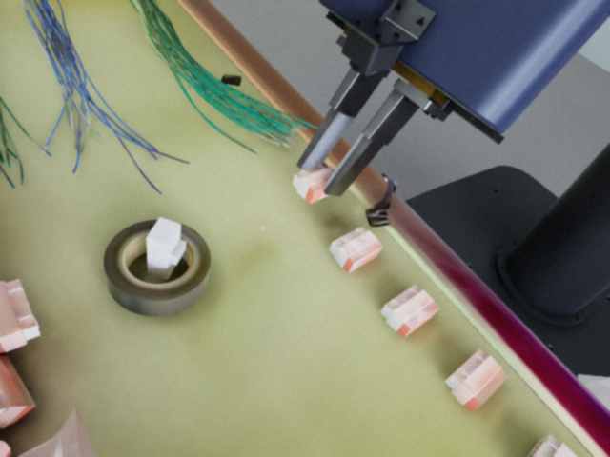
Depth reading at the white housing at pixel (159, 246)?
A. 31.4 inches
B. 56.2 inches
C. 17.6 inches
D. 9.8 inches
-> D. 9.8 inches
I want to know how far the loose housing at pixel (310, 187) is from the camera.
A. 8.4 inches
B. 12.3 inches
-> B. 12.3 inches
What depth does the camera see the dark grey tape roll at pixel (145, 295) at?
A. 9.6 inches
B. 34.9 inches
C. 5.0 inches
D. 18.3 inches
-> A. 9.6 inches
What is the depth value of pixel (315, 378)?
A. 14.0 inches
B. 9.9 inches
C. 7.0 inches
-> B. 9.9 inches
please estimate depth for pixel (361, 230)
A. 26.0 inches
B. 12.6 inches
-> B. 12.6 inches
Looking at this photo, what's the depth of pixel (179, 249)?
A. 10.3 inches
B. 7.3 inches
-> A. 10.3 inches
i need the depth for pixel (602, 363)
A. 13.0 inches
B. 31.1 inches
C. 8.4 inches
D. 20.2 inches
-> B. 31.1 inches
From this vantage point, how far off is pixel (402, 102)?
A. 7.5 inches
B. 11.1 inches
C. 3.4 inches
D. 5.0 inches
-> B. 11.1 inches
